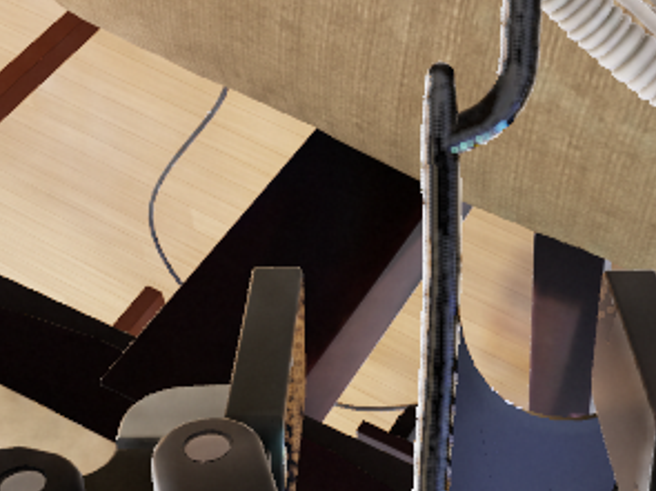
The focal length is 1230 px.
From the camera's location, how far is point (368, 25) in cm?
63.2

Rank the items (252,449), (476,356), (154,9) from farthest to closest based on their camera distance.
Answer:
(476,356)
(154,9)
(252,449)

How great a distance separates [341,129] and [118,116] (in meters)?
1.130

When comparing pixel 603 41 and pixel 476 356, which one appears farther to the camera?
pixel 476 356

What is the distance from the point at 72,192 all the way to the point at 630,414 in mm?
1964

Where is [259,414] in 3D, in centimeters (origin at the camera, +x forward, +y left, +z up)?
(14.1, 0.8, -1.9)

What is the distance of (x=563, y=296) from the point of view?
137.4cm

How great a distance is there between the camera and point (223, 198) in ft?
5.946

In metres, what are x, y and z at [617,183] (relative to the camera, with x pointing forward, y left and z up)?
(0.620, -0.147, 0.032)

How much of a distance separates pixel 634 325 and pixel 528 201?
53.0 cm

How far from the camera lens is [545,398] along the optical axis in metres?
1.543

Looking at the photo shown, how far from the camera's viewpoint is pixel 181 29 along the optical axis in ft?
2.372

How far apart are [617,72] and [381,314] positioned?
504 mm

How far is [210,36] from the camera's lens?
28.12 inches

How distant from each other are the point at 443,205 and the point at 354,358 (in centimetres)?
52.2

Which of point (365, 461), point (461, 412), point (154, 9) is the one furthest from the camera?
point (154, 9)

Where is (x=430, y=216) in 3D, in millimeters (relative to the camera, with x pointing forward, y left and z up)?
(212, -18, 5)

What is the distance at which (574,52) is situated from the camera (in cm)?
56.8

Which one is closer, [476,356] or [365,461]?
[365,461]

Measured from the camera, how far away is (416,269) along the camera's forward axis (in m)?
0.765

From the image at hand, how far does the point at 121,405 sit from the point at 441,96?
500 mm

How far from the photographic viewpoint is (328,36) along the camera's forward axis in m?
0.657

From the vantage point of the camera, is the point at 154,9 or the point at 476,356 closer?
the point at 154,9
